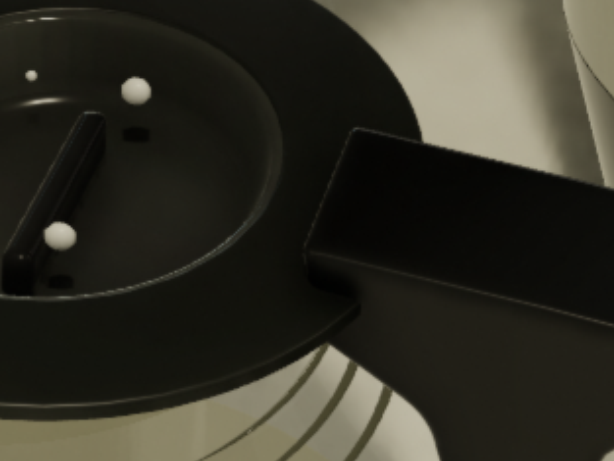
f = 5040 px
Question: How far from the camera would you say the spot at pixel (238,204) is? Tell me briefly.
Answer: Estimated at 61.8cm.

Question: Distance of the spot at pixel (175,189) from the lens? Tell me briefly.
Answer: Depth: 62.2cm.

Question: How much distance lies between the spot at pixel (238,204) and the spot at pixel (97,159), point to point? Tell me briefly.
Answer: Looks like 1.9cm.

